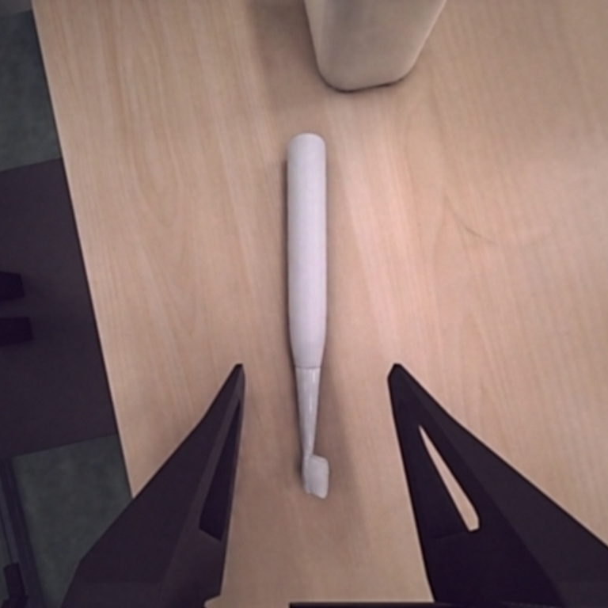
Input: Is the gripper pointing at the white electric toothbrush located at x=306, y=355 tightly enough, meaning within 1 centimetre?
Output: No.
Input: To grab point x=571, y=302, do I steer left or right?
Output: right
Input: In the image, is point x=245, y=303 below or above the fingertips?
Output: Point x=245, y=303 appears above the fingertips in the image.
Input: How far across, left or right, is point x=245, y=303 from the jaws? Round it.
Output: Something like 4 centimetres left.
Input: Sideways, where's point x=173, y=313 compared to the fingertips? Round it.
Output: Close to 9 centimetres left.
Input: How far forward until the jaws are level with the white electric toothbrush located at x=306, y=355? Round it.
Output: Roughly 3 centimetres.
